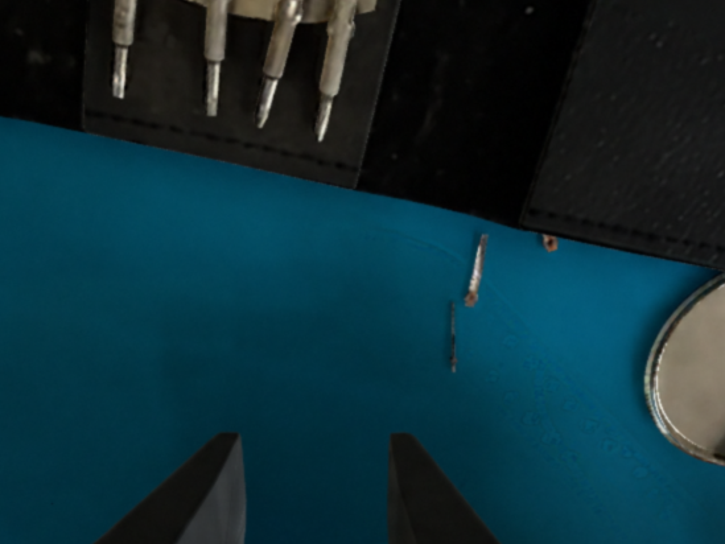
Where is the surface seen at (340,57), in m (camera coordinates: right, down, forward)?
(-0.003, -0.032, 0.107)

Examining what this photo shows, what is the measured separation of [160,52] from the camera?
111mm

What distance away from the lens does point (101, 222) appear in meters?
0.13

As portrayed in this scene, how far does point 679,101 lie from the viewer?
11.4 cm

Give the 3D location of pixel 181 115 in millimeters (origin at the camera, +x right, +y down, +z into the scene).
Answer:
(-29, -25, 115)

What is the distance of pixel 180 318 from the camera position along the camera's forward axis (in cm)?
13.5

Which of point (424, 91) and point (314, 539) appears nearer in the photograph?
point (424, 91)

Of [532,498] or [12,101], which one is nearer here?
[12,101]

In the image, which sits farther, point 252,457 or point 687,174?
point 252,457

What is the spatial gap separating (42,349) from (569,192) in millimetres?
101

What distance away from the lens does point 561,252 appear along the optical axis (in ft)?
0.43

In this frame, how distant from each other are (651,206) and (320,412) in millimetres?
73

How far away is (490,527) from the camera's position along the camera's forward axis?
0.16 metres

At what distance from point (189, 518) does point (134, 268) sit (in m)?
0.07

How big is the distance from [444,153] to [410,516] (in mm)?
68

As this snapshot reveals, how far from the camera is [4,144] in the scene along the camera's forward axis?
0.12m

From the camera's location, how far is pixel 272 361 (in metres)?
0.14

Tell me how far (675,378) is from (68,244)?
0.12m

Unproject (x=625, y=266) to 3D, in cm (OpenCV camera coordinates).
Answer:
(4.8, -0.1, 13.1)

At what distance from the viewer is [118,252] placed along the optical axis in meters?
0.13

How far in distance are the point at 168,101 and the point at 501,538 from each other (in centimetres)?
11.4
